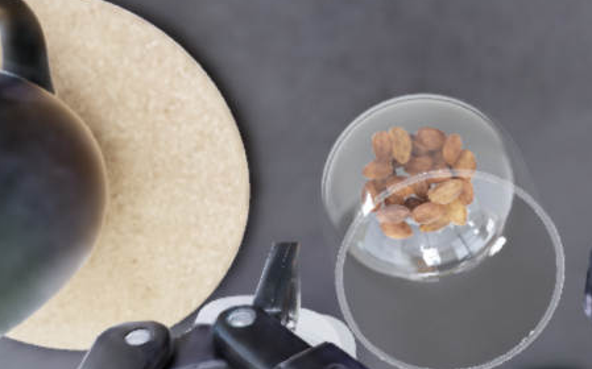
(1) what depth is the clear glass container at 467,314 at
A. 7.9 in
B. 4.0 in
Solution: A. 7.9 in
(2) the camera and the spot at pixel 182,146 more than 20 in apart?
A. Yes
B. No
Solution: B. No
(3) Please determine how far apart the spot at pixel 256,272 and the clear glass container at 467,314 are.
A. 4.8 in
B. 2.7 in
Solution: A. 4.8 in
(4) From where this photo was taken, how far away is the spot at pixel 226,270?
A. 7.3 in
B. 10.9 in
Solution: B. 10.9 in
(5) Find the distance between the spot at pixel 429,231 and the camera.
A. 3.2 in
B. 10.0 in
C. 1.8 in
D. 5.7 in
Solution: B. 10.0 in
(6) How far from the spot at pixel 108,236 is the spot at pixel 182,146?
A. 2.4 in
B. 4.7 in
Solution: A. 2.4 in
